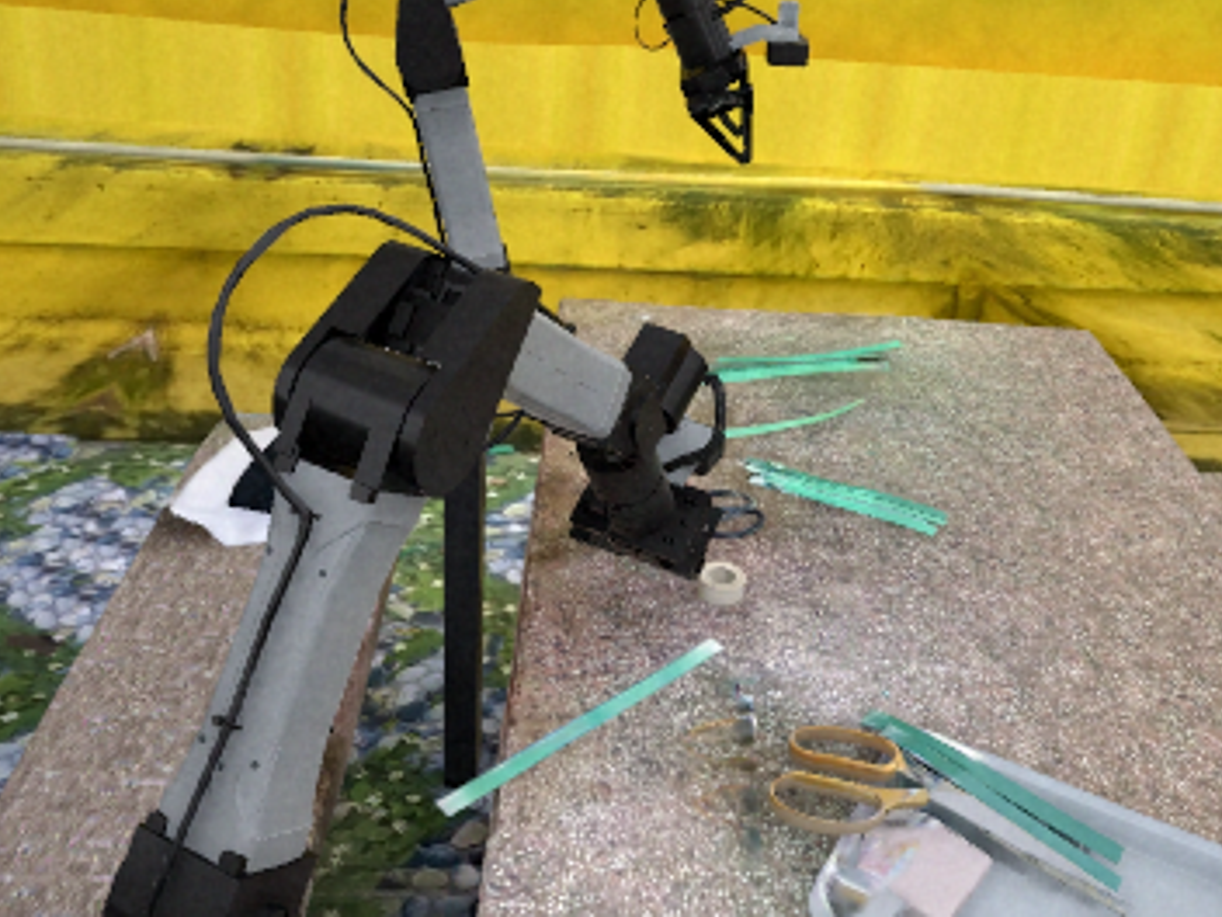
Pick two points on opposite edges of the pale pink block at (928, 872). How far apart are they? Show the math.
True size ≈ 7.8 cm
Opposite edges: (872, 830), (967, 902)
Size in the image = √((967 − 872)² + (902 − 830)²) = 119 px
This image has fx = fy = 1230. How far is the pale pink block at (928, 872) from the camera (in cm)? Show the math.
Depth = focal length × true size ÷ size in the image = 1230 × 7.8 ÷ 119 = 80.6 cm
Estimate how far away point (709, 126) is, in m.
1.23
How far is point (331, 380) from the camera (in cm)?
61.5
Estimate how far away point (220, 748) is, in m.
0.59
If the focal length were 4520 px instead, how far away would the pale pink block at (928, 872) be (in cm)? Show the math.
Depth = focal length × true size ÷ size in the image = 4520 × 7.8 ÷ 119 = 296.3 cm
